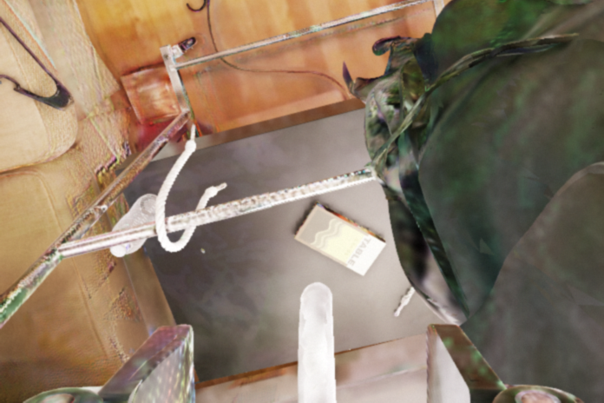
The hand is nearer to either the spot at (559, 85) or the spot at (537, 266), and that one is the spot at (537, 266).
